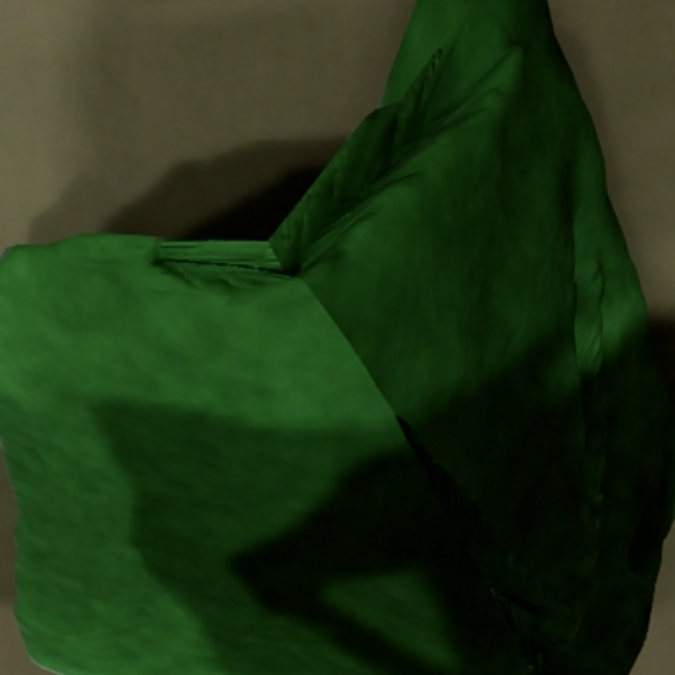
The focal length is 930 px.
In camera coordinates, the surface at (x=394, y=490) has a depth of 110 mm.
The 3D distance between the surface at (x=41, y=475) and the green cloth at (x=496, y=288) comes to 70 mm.
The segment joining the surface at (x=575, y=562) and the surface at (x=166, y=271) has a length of 79 mm.
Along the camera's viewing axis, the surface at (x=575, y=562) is 138 mm out.
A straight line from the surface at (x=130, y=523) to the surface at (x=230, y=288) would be 57 mm long.
